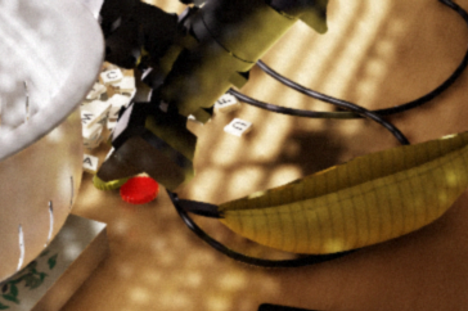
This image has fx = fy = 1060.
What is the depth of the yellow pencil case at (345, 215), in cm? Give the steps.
Actual size ≈ 6.2 cm
Edge pixels: (334, 166), (354, 249)
Size in the image = √((354 − 334)² + (249 − 166)²) = 85 px
Depth = focal length × actual size / size in the image = 1060 × 6.2 / 85 = 77.3 cm
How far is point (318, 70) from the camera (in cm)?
97.7
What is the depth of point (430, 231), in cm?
79.2
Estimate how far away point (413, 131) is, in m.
0.89
